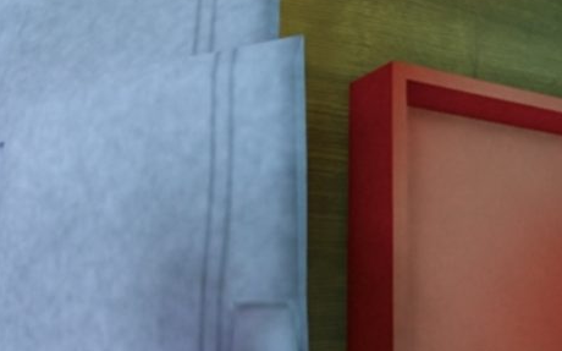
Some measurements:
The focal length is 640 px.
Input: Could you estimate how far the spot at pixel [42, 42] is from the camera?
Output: Approximately 16.5 cm.
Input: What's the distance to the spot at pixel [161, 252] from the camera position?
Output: Approximately 12.5 cm.
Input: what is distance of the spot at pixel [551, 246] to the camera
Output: Approximately 38.7 cm.
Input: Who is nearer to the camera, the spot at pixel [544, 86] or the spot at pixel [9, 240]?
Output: The spot at pixel [9, 240].
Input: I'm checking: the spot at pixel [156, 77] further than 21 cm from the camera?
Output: Nope.
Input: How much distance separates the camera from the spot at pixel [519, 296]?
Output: Approximately 36.9 cm.
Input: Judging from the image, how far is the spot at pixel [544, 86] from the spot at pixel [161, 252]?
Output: Approximately 35.4 cm.
